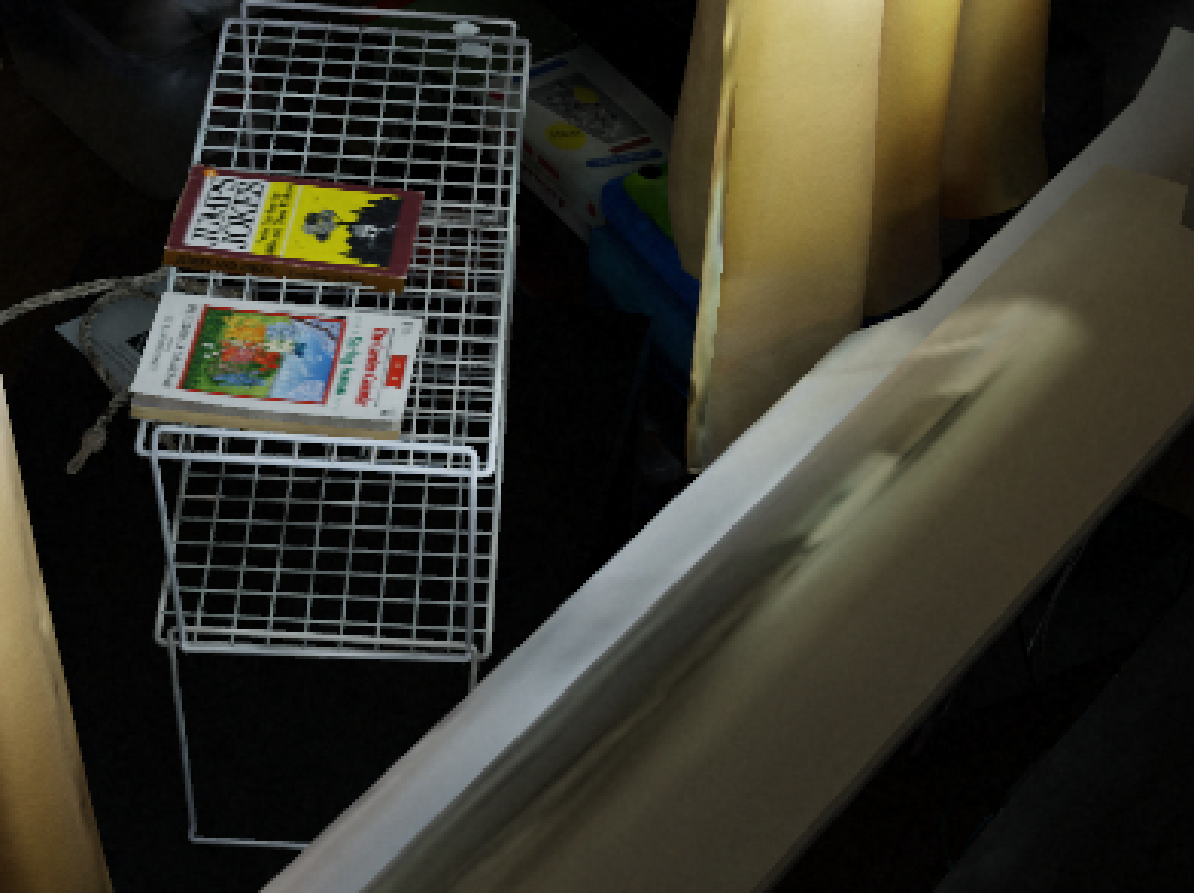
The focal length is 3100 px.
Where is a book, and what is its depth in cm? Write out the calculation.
Pixel: (268, 375)
Endpoints: (142, 354), (409, 382)
Size in the image = sqrt((409 - 142)^2 + (382 - 354)^2) = 268 px
True size ≈ 19.2 cm
Distance from the camera = focal length * true size / size in the image = 3100 * 19.2 / 268 = 222.1 cm
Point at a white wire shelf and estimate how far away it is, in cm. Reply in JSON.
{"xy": [475, 47], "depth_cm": 253.0}
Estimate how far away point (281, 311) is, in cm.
226.2
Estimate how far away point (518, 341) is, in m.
2.870
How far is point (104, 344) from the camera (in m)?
2.852
